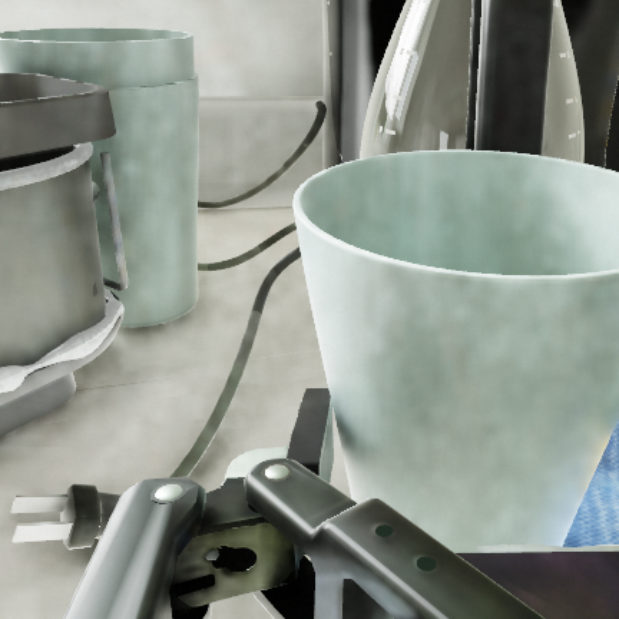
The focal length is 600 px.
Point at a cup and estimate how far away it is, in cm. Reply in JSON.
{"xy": [485, 268], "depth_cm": 18.6}
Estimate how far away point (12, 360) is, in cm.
22.2
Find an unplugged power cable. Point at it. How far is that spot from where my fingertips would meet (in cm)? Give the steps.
Where the fingertips would meet: at (484, 399), depth ≈ 17.1 cm
Unplugged power cable: at (79, 520), depth ≈ 18.5 cm
Ahead = object depth - fingertip depth = 18.5 - 17.1 = 1.4 cm
Right of the fingertips ≈ -12.4 cm
Down from the fingertips ≈ 4.0 cm
Total distance = √(ahead² + right² + down²) = √(1.4² + (-12.4)² + 4.0²) = 13.1 cm
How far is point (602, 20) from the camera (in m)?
0.342
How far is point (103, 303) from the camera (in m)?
0.261
